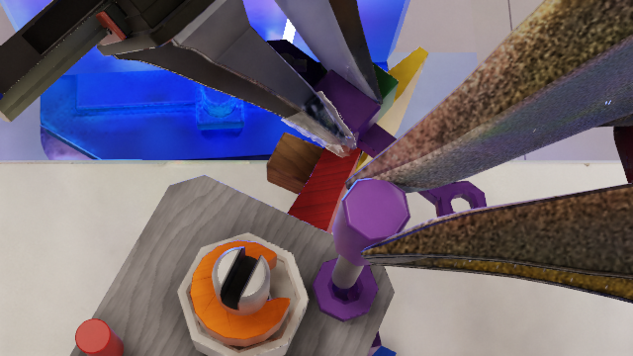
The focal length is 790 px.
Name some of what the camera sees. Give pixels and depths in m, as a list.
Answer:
- slotted metallic cylinder [242,286]: 0.198 m
- purple-headed cylinder [358,221]: 0.165 m

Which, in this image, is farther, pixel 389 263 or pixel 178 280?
pixel 178 280

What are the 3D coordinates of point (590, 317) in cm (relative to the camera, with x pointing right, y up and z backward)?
(15.1, -7.7, -43.4)

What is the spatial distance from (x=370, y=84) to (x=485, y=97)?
4.69 inches

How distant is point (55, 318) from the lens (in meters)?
0.41

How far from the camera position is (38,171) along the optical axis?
17.36 inches

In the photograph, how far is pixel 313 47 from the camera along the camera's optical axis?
0.28m

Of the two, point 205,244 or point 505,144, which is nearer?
point 505,144

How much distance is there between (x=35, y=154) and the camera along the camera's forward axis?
1.23m

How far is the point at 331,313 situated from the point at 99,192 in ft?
0.81

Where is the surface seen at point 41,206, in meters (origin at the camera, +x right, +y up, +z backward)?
(-0.151, -0.015, -0.434)

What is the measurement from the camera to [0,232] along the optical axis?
0.43m

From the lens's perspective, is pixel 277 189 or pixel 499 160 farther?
pixel 277 189

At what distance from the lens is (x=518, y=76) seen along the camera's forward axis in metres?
0.15

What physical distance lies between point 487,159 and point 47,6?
127 millimetres

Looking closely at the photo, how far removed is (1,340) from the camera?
1.335 feet

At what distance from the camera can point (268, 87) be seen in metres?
0.25

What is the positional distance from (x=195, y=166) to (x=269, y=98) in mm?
185
